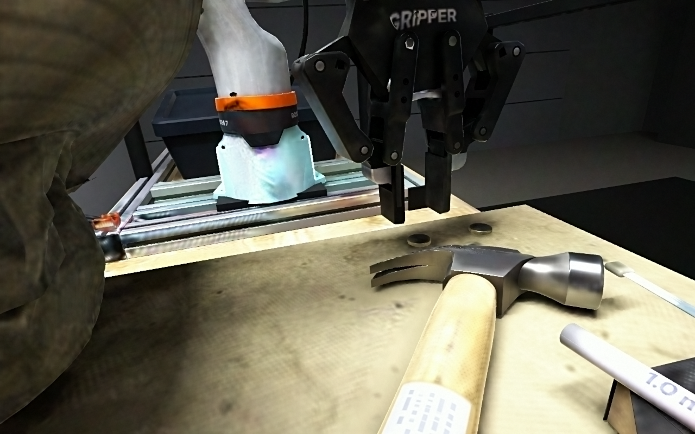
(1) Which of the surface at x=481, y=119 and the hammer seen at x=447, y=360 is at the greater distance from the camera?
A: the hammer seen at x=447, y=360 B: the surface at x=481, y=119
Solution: B
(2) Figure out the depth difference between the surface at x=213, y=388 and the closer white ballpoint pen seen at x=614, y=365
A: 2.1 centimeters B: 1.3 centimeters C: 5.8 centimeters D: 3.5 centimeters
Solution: D
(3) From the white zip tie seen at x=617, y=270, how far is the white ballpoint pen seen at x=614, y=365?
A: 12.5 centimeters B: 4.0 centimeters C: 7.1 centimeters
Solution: C
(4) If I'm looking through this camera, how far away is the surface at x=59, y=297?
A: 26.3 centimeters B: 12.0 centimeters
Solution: B
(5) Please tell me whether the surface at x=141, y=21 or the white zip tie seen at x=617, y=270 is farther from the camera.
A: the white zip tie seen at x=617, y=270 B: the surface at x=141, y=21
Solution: A
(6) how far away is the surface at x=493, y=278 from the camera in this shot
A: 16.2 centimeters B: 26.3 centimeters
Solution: A
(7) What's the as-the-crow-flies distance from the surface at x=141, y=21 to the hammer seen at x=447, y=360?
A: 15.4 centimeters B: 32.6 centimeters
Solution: A
